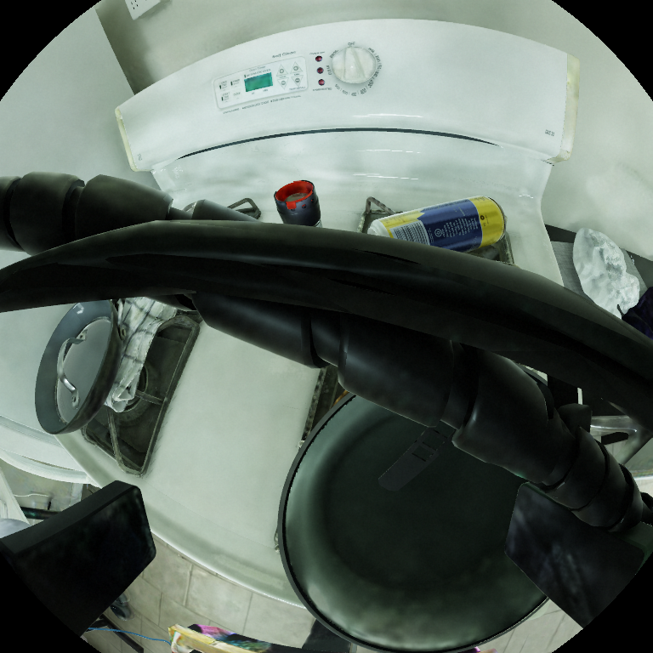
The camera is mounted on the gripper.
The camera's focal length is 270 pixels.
<question>camera to point column 479, row 65 distance pls
Answer in cm.</question>
<answer>17.7 cm</answer>
<question>Compare the depth of point column 314, row 627 and the oven knob at column 354, row 61; which is closer to the camera?</question>
<answer>The oven knob at column 354, row 61</answer>
<question>Tell me how far into the scene the crumpled white cloth at column 604, row 256 sits, measured from the camera. Answer in cm.</question>
<answer>39.1 cm</answer>
<question>23 cm — is point column 600, row 214 closer than that to the camera?</question>
<answer>No</answer>
<question>Of the two, the grate at column 195, row 326 and point column 534, row 276, which one is farther back?</question>
<answer>The grate at column 195, row 326</answer>
<question>Camera-wise, point column 219, row 553 or point column 334, row 78, which is closer?</question>
<answer>Point column 219, row 553</answer>
<question>Tell me the distance from the camera to point column 250, row 471. Answer in cm.</question>
<answer>23.2 cm</answer>
